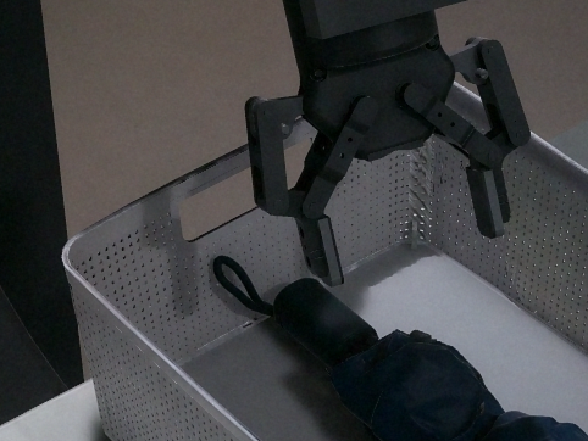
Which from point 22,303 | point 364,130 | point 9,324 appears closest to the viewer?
point 364,130

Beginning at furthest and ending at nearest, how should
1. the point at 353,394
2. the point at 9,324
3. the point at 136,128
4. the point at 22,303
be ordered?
the point at 136,128, the point at 22,303, the point at 9,324, the point at 353,394

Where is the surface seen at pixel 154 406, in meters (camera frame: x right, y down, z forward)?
(-0.074, 0.098, 0.991)

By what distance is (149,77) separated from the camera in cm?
269.0

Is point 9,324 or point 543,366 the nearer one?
point 543,366

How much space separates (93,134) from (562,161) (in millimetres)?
1569

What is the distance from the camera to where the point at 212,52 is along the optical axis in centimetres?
273.6

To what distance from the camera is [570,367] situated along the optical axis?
1116mm

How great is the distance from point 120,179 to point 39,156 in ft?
2.682

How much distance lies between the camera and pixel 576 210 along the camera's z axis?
1.084m

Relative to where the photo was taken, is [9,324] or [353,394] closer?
[353,394]

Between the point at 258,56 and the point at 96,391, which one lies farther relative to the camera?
the point at 258,56

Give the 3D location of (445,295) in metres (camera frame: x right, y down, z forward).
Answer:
(0.094, 0.047, 1.167)

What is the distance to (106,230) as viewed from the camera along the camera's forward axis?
3.410 ft

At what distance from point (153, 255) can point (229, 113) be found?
1555 mm

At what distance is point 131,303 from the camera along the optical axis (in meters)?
1.074

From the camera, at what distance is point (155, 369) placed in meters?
0.967

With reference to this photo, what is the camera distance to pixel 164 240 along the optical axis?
107.4 centimetres

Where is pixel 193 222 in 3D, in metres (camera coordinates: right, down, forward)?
(-0.130, 0.002, 2.433)

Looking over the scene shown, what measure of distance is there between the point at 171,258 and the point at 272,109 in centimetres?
16.8

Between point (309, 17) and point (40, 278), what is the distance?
0.923 m

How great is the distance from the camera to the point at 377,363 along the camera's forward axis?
1.057 m
